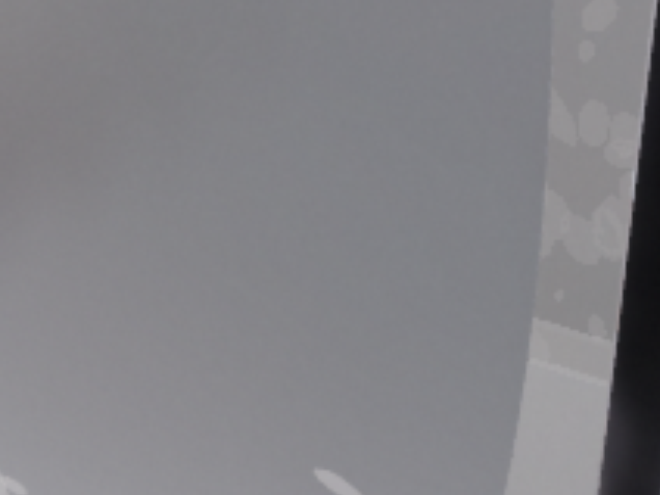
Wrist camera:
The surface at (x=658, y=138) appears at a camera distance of 0.08 metres.
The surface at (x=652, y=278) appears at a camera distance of 0.09 metres.
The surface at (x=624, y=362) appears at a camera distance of 0.10 metres.
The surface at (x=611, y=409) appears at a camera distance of 0.10 metres.
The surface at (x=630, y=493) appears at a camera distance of 0.11 metres.
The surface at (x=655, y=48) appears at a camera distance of 0.08 metres.
